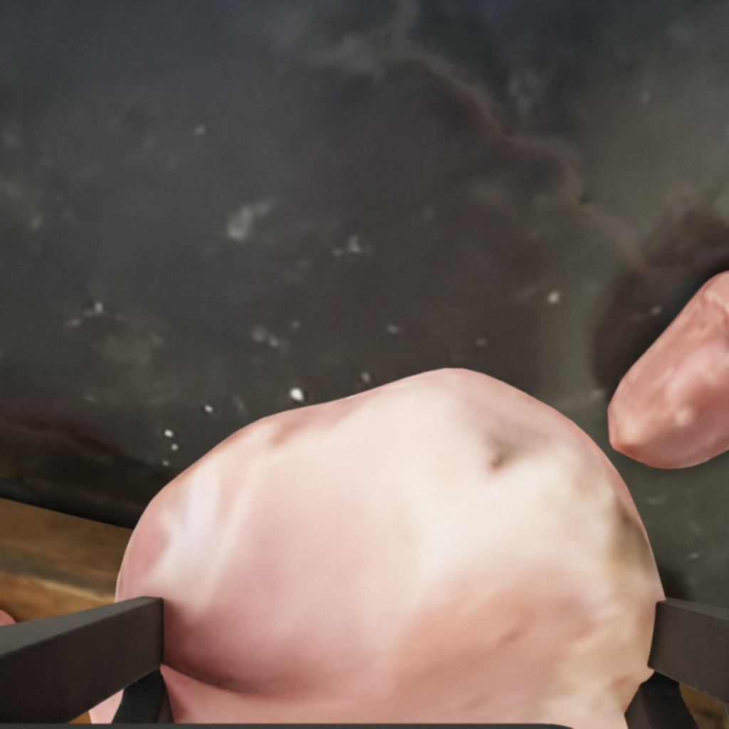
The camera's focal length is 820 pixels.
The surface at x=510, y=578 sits 106 millimetres from the camera.
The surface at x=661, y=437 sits 185 millimetres from the camera.
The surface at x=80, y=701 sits 91 millimetres from the camera.
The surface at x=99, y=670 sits 96 millimetres from the camera.
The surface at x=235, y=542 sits 114 millimetres from the camera.
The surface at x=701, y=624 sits 102 millimetres from the camera.
